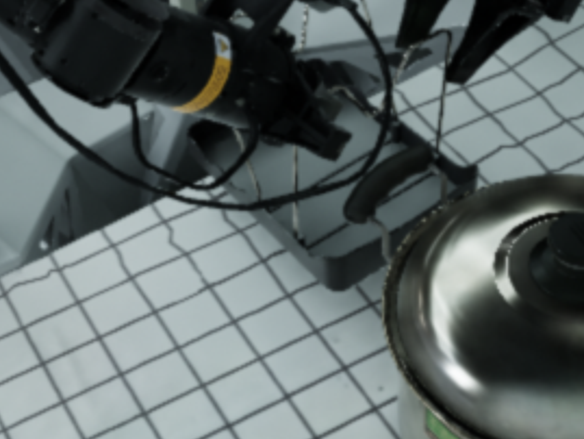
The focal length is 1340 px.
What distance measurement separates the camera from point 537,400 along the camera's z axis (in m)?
0.780

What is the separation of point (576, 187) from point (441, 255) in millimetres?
99

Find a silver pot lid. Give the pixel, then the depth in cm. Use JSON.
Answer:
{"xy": [539, 270], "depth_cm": 81.6}

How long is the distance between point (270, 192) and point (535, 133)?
0.233 meters

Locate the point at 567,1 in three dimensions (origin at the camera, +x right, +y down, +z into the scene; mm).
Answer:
(175, -141, 894)

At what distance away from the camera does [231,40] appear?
0.779 metres

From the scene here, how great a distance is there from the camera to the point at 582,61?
3.887 ft

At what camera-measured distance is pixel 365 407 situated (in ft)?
3.153

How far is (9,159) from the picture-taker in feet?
3.921

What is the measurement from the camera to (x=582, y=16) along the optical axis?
1.224 metres

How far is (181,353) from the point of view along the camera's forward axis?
998mm

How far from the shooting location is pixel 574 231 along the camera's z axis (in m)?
0.799

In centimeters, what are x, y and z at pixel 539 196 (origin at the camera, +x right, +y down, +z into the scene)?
(15.2, -1.5, 86.9)
